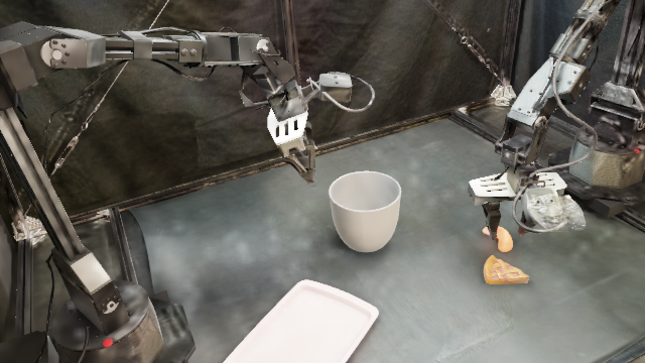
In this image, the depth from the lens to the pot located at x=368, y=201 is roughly 1000 mm.
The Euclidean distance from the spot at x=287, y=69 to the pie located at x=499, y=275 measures 468 mm.
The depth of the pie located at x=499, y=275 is 858 mm.
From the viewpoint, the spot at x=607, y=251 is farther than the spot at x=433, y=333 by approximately 127 mm.
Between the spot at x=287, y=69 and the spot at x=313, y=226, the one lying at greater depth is the spot at x=313, y=226.
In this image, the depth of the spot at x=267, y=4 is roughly 1073 mm.
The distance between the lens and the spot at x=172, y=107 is 1078 mm.
